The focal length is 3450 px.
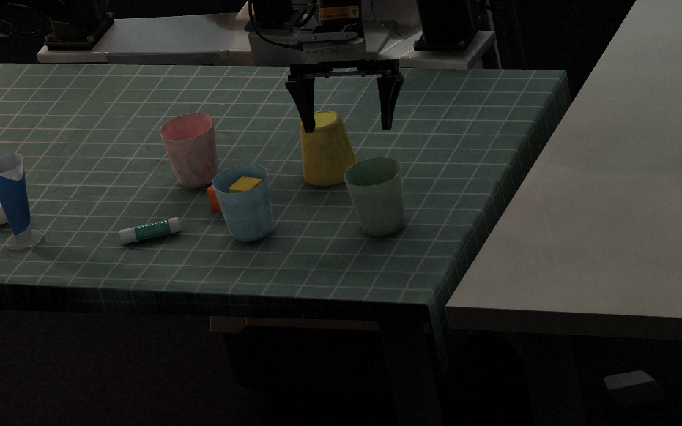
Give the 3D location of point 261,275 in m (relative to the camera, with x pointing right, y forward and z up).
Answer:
(-0.104, 4.475, -0.081)

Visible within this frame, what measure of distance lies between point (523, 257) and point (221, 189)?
43.4 centimetres

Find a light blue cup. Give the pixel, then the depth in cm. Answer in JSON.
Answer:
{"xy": [257, 221], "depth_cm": 453.7}

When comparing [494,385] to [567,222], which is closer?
[567,222]

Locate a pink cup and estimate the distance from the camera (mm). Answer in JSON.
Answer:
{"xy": [199, 159], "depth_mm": 4683}

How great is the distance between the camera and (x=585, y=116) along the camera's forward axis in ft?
15.39

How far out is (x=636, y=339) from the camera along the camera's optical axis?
5.58m

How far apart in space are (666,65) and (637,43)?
0.285 feet

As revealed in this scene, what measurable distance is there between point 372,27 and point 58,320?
3.475 feet

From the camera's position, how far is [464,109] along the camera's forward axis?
4.77 m

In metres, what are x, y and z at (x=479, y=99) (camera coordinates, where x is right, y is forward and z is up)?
(0.192, 4.785, 0.157)

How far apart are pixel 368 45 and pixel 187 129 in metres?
0.50

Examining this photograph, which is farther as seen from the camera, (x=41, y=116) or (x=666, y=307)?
(x=41, y=116)

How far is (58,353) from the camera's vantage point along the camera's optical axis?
19.285ft

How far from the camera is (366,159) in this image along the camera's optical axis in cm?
452.0

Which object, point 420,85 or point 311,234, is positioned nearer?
point 311,234

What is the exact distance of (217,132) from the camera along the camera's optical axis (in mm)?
4843

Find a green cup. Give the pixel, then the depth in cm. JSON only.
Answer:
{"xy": [379, 206], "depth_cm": 447.5}

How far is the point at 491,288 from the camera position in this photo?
14.260 ft

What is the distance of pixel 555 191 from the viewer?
178.26 inches
